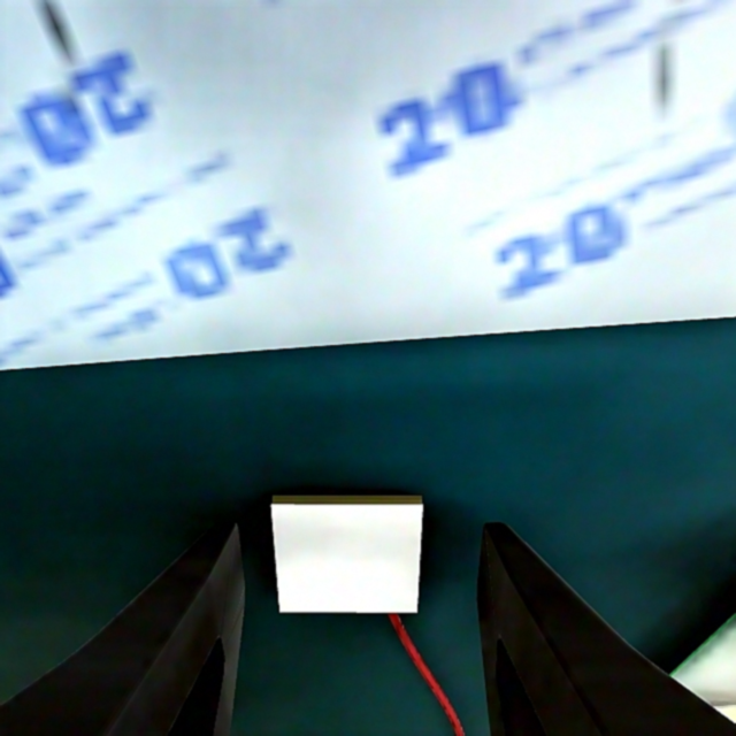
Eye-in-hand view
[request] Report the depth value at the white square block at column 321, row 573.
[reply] ~102 mm
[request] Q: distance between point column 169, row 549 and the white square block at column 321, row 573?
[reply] ~23 mm
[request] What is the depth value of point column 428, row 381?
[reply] ~91 mm
